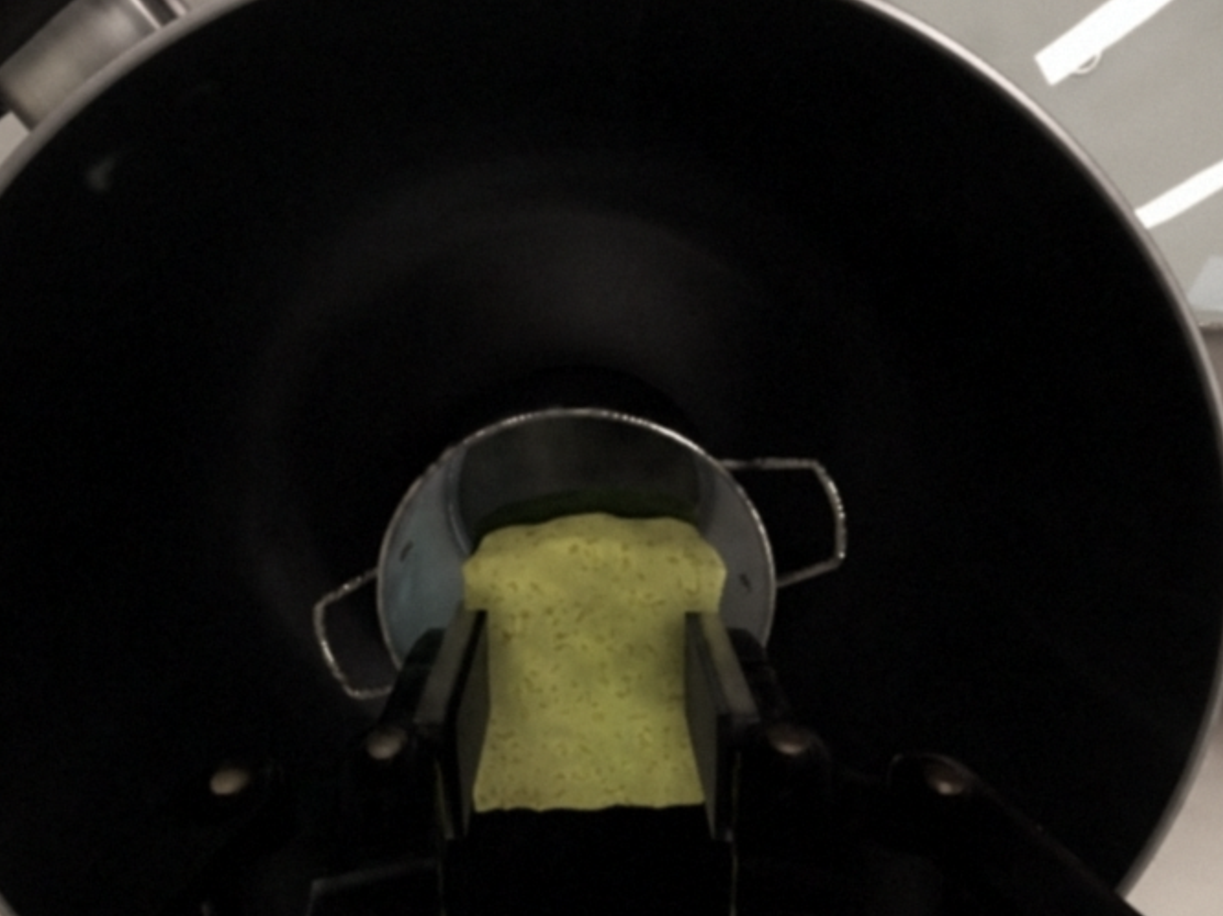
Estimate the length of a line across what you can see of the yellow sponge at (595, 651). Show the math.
Actual size: about 6.4 cm
Opposite edges: (590, 488), (600, 807)
Size in pixels = sqrt((600 - 590)^2 + (807 - 488)^2) = 319 px
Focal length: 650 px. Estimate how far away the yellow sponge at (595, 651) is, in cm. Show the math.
Depth = focal length * actual size / size in pixels = 650 * 6.4 / 319 = 13.0 cm
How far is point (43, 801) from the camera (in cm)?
13.9
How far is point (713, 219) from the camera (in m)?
0.197
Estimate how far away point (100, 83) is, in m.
0.094
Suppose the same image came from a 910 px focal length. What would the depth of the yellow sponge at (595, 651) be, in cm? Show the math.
Depth = focal length * actual size / size in pixels = 910 * 6.4 / 319 = 18.3 cm
